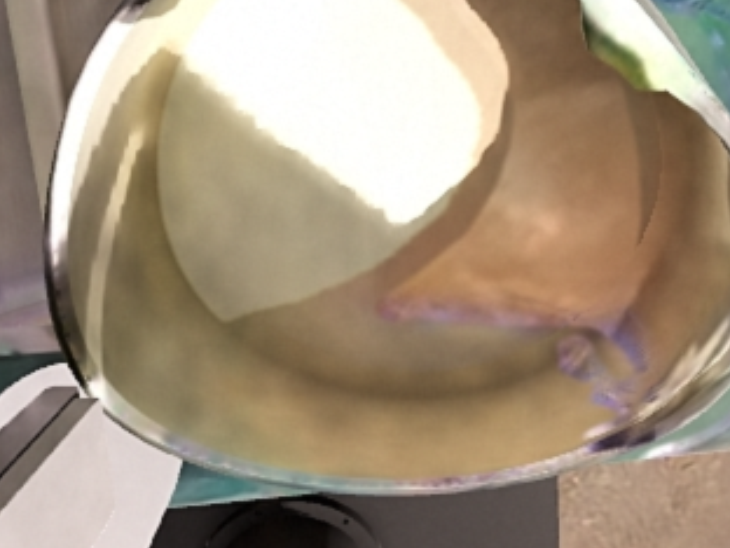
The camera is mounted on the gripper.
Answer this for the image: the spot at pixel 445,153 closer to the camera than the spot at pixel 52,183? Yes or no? no
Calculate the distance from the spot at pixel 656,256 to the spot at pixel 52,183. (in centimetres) 15.1
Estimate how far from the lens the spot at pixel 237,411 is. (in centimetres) 17.9
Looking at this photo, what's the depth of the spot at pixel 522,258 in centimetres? 18.9
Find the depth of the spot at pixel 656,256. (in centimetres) 18.6
